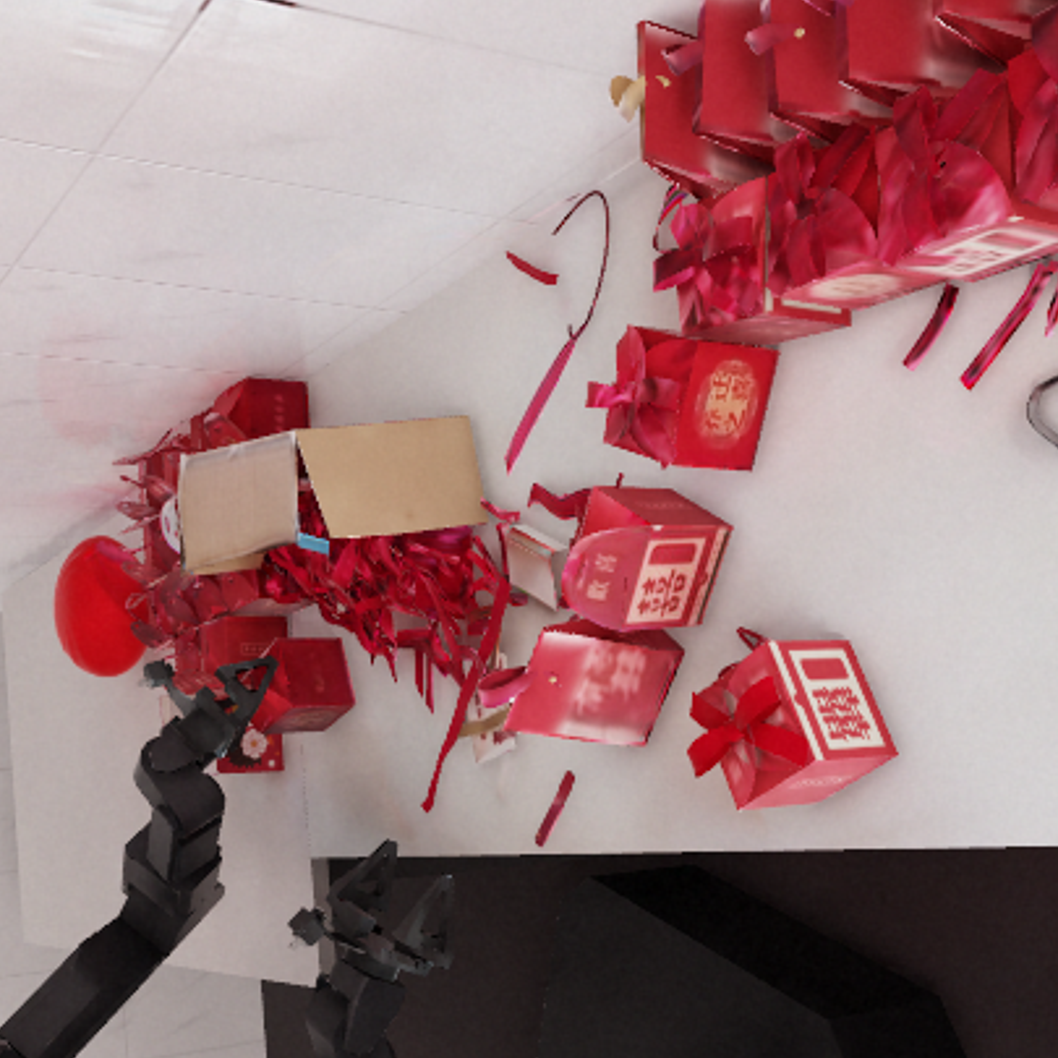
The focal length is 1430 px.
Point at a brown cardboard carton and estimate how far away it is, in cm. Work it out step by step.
Location: (387, 479)
Opposite edges: (312, 428), (333, 537)
Span in the image = sqrt((333 - 312)**2 + (537 - 428)**2) = 111 px
Physical span ~ 11.4 cm
Depth = focal length * physical span / span in the image = 1430 * 11.4 / 111 = 146.9 cm
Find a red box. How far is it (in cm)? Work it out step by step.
Location: (803, 719)
Opposite edges: (687, 754), (864, 678)
Span in the image = sqrt((864 - 687)**2 + (754 - 678)**2) = 193 px
Physical span ~ 14.3 cm
Depth = focal length * physical span / span in the image = 1430 * 14.3 / 193 = 106.0 cm
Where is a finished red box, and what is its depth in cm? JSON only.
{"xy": [960, 225], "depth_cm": 88.7}
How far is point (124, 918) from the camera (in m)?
1.887
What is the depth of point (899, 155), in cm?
92.1
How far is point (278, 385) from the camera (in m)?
1.829
